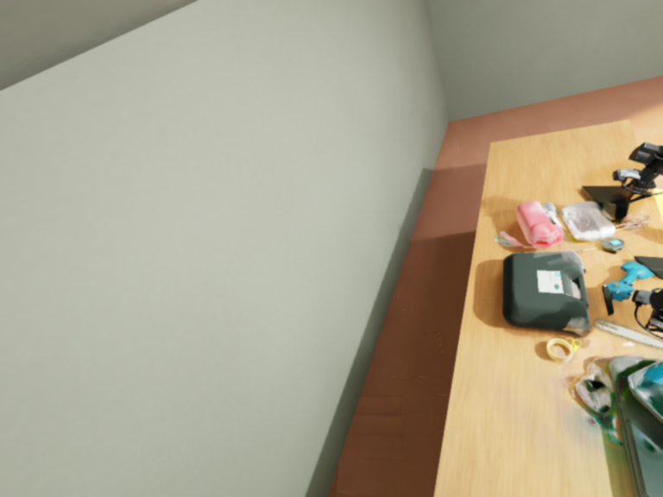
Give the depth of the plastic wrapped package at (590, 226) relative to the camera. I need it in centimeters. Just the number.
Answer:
148
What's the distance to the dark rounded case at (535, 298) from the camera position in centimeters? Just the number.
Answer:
130
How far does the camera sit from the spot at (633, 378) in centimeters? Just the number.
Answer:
100
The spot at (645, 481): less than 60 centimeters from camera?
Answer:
No.
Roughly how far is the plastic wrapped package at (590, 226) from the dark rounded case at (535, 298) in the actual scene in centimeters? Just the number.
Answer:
55
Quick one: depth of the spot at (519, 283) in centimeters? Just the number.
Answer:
137
